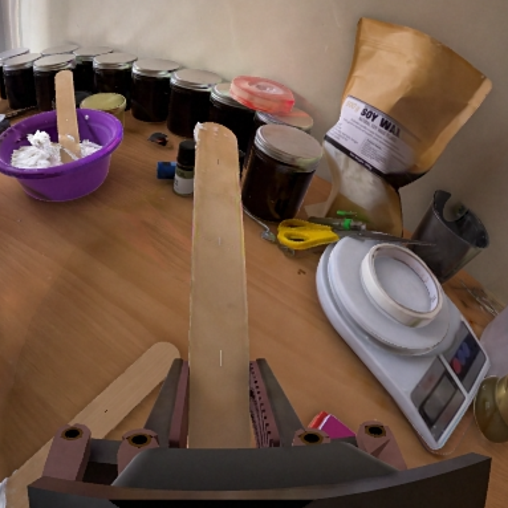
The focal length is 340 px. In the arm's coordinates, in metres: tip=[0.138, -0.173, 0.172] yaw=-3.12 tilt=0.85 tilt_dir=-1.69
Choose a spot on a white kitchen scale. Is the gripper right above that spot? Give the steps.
White kitchen scale: pixel (403, 365)
Where the gripper would land: (193, 434)
Gap right in the image ≈ 0.186 m
Gap up in the image ≈ 0.051 m
Image right, in the arm's axes = (cos(yaw), sin(yaw)) = (cos(-3.12), sin(-3.12)) = (-1.000, -0.022)
Image up, in the arm's axes = (-sin(yaw), cos(yaw)) = (0.022, -1.000)
Move = gap right × image right + gap up × image up = 0.186 × (-1.000, -0.022) + 0.051 × (0.022, -1.000) = (-0.185, -0.055) m
Target = tip + move = (0.138, -0.173) + (-0.185, -0.055) = (-0.047, -0.228) m
Length of the move = √((-0.185)² + (-0.055)²) = 0.193 m
Lined up (within 0.02 m)? 0.193 ≥ 0.02, so no
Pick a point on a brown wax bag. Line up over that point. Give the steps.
Brown wax bag: pixel (377, 131)
Where the gripper would land: (193, 434)
Gap right in the image ≈ 0.164 m
Gap up in the image ≈ 0.250 m
Image right, in the arm's axes = (cos(yaw), sin(yaw)) = (cos(-3.12), sin(-3.12)) = (-1.000, -0.022)
Image up, in the arm's axes = (-sin(yaw), cos(yaw)) = (0.022, -1.000)
Move = gap right × image right + gap up × image up = 0.164 × (-1.000, -0.022) + 0.250 × (0.022, -1.000) = (-0.159, -0.254) m
Target = tip + move = (0.138, -0.173) + (-0.159, -0.254) = (-0.021, -0.427) m
Length of the move = √((-0.159)² + (-0.254)²) = 0.300 m
Lined up before moving (within 0.02 m)? 0.300 ≥ 0.02, so no
